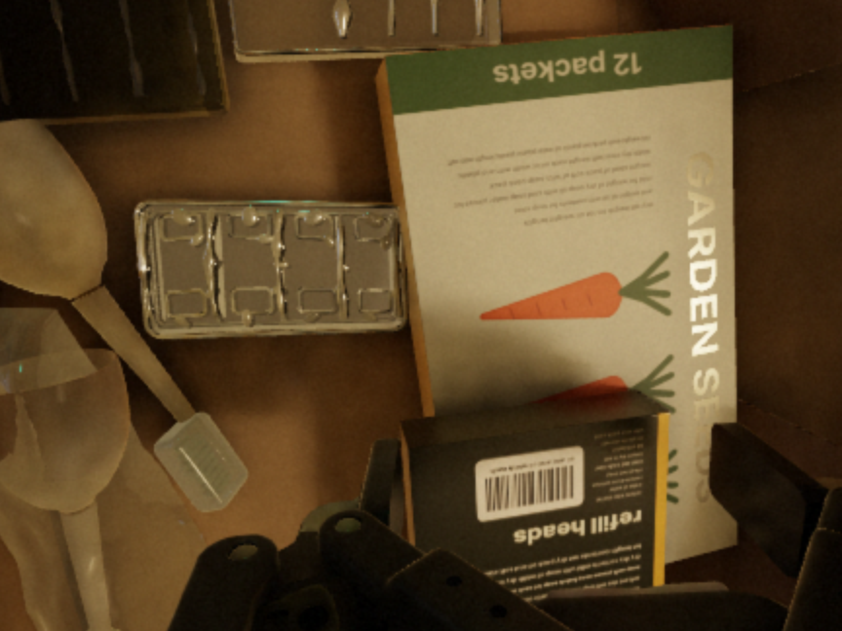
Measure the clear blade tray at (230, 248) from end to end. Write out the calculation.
Actual size ≈ 8.0 cm
Endpoints: (138, 270), (405, 261)
Size in pixels = √((405 - 138)² + (270 - 261)²) = 267 px
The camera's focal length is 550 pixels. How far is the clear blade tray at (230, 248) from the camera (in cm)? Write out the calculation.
Distance from the camera = focal length · actual size / size in pixels = 550 · 8.0 / 267 = 16.5 cm
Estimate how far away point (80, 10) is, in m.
0.150
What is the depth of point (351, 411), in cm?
20.5
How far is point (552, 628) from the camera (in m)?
0.075
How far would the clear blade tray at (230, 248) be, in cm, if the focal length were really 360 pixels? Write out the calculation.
Distance from the camera = focal length · actual size / size in pixels = 360 · 8.0 / 267 = 10.8 cm
